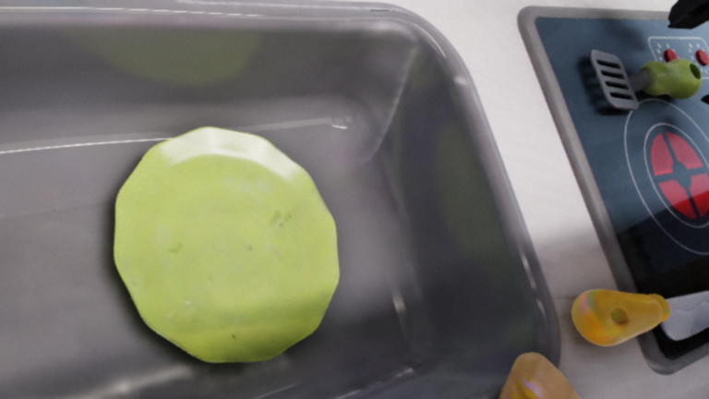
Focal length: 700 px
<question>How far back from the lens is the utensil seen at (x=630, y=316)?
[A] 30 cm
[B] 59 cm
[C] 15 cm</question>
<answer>A</answer>
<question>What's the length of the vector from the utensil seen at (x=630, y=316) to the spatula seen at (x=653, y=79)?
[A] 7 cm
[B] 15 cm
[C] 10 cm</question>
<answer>B</answer>
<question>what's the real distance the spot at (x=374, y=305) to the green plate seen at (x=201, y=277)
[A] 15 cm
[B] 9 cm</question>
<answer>B</answer>
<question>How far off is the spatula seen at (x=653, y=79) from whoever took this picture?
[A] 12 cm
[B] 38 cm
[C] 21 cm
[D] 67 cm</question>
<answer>B</answer>
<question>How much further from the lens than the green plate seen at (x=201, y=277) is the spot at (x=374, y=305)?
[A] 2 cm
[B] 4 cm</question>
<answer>B</answer>
